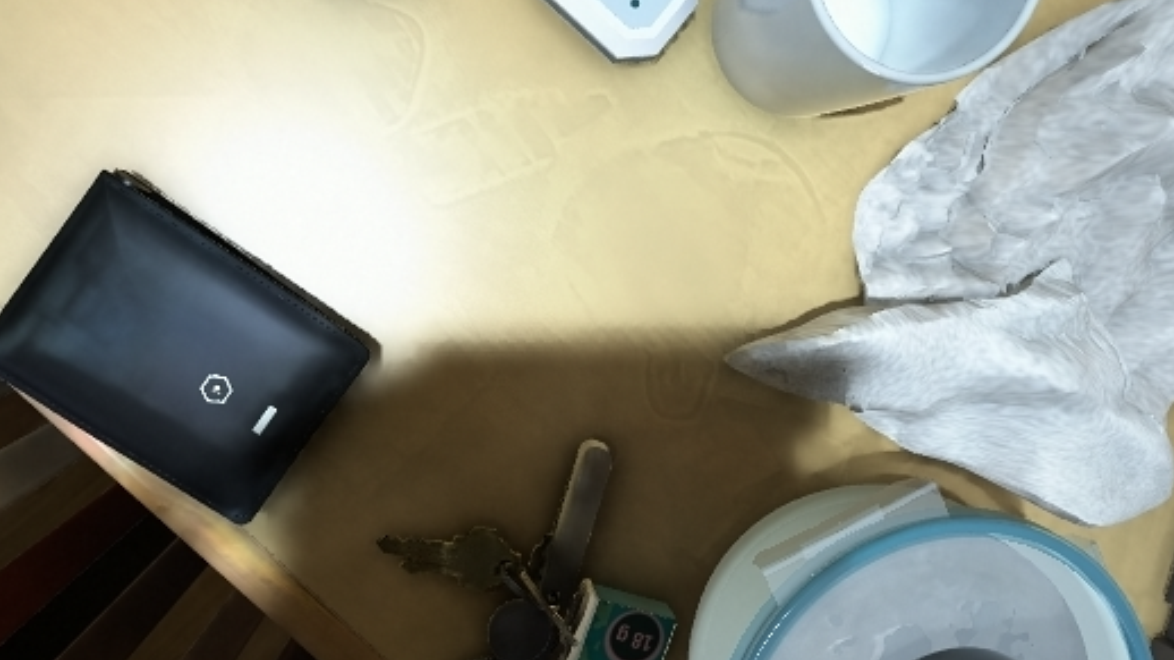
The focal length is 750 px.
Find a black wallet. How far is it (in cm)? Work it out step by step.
Location: (216, 386)
Edge pixels: (38, 257), (303, 446)
Apparent size = √((303 − 38)² + (446 − 257)²) = 325 px
Physical size ≈ 11.4 cm
Depth = focal length × physical size ÷ apparent size = 750 × 11.4 ÷ 325 = 26.3 cm
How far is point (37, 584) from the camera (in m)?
0.32
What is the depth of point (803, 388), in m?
0.29
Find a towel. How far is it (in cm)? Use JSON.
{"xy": [1059, 191], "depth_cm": 28.2}
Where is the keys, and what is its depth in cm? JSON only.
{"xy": [526, 622], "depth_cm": 31.2}
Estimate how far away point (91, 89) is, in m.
0.27
